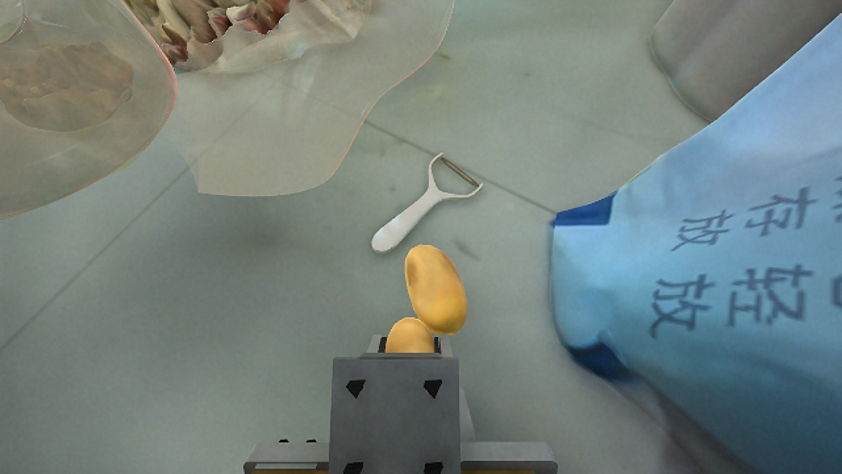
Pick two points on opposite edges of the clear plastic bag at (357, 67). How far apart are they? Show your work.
Physical size ≈ 33.3 cm
Endpoints: (187, 163), (451, 15)
Size in the image = sqrt((451 - 187)^2 + (163 - 15)^2) = 303 px
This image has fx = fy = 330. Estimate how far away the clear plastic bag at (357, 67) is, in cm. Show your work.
Distance = focal length * physical size / size in the image = 330 * 33.3 / 303 = 36.3 cm
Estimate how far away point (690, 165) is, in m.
0.23
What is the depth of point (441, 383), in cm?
6.9
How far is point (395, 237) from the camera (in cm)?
29.8
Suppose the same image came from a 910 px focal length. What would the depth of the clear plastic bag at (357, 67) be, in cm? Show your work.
Distance = focal length * physical size / size in the image = 910 * 33.3 / 303 = 100.0 cm
